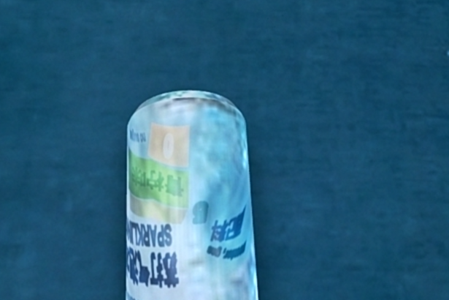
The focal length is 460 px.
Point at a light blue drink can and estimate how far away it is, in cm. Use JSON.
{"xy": [196, 252], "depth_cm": 17.2}
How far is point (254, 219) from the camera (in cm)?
23.2
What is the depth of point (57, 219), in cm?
23.2
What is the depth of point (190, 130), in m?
0.185
